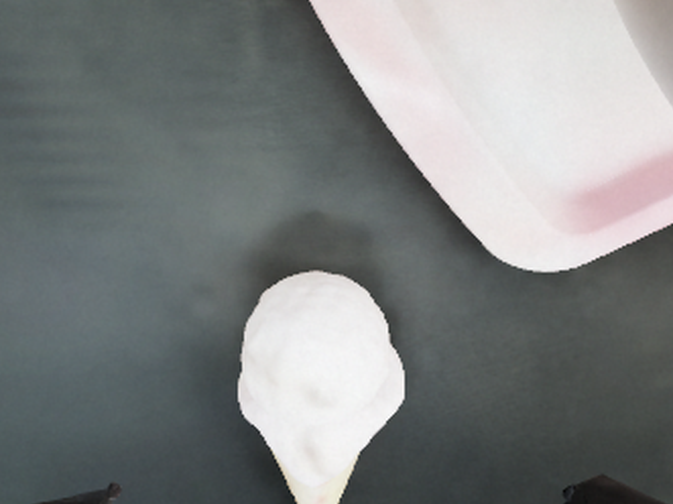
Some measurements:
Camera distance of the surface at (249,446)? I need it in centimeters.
27.4 centimeters
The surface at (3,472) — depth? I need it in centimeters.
27.7 centimeters
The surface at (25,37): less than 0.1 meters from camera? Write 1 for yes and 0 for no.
0
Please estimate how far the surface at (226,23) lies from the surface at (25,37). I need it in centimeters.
4.7 centimeters
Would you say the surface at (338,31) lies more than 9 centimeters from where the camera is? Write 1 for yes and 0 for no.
1
